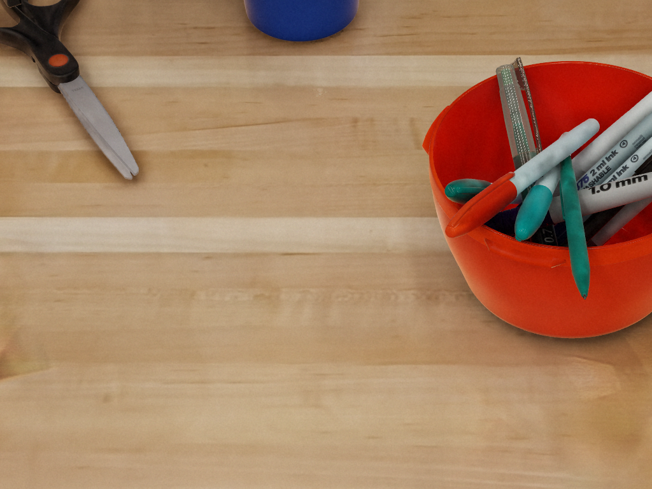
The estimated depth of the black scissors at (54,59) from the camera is 1.3 meters.
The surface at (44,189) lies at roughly 1.3 meters from the camera.
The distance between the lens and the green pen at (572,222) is 1.1 meters.
